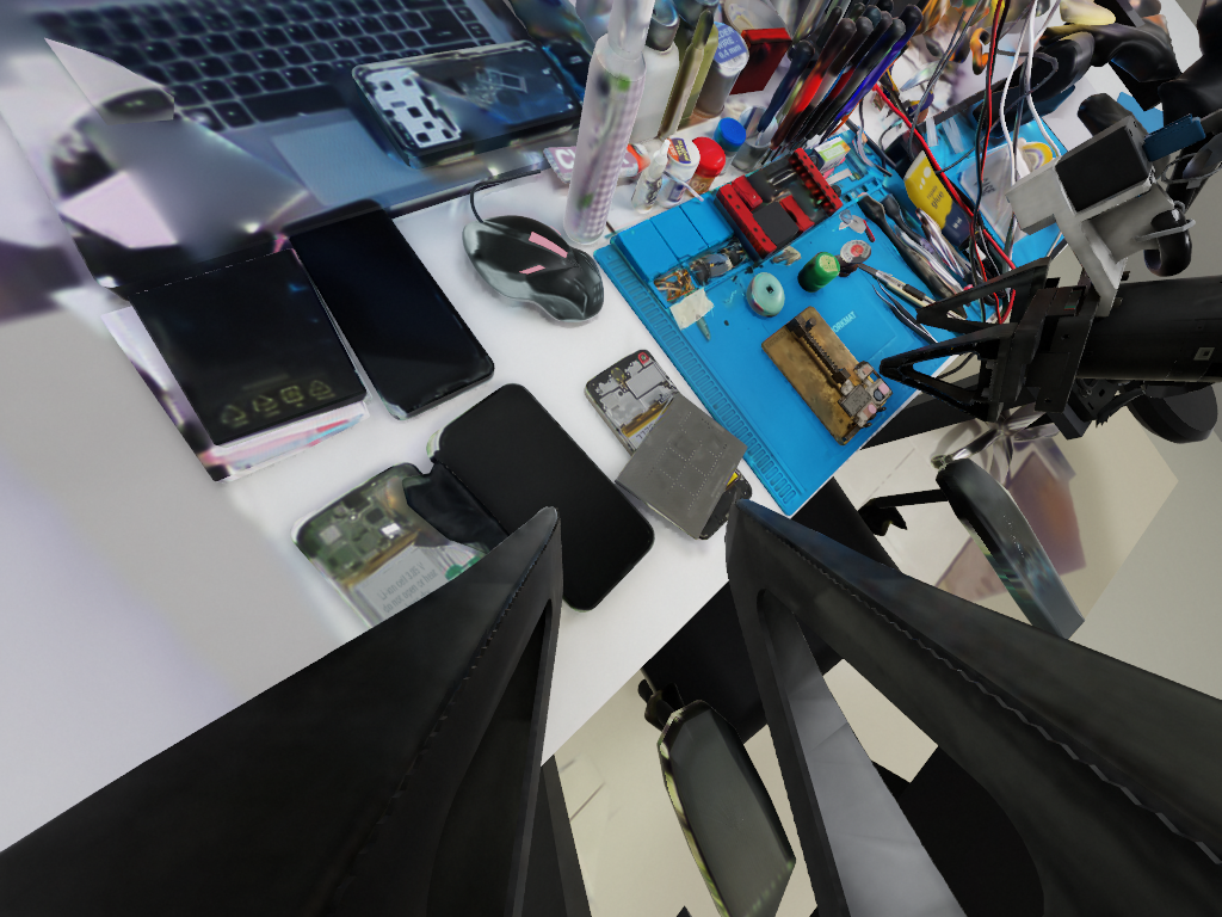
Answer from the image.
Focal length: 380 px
[request] How far does the black box at pixel [224, 336] lie from the point of view of this shot?
[reply] About 22.8 centimetres.
[request] How much jaw opening does the gray metal stencil require?
[reply] About 7.8 centimetres.
[request] Looking at the pink plaid spray bottle at pixel [618, 106], how wide is it?
[reply] About 3.4 centimetres.
